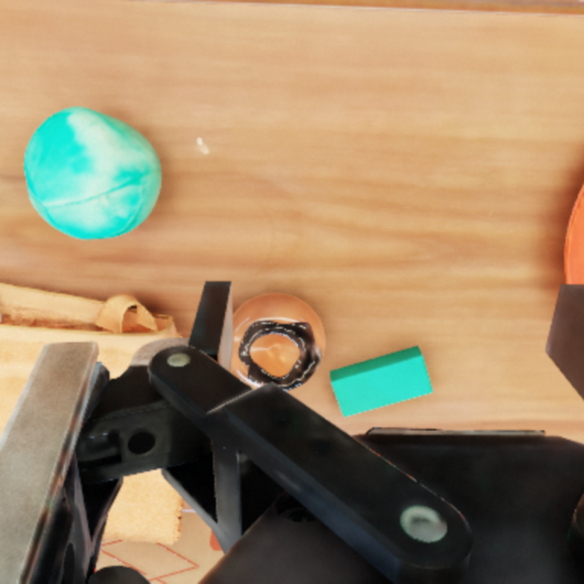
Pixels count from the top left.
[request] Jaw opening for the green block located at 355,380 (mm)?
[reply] 32mm
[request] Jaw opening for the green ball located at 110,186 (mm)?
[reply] 64mm
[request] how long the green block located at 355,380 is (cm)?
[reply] 6.0cm
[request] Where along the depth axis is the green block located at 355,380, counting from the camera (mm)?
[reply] 371mm
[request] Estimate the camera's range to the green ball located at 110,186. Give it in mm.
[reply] 270mm
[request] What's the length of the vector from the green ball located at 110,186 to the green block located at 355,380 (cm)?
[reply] 19.3cm
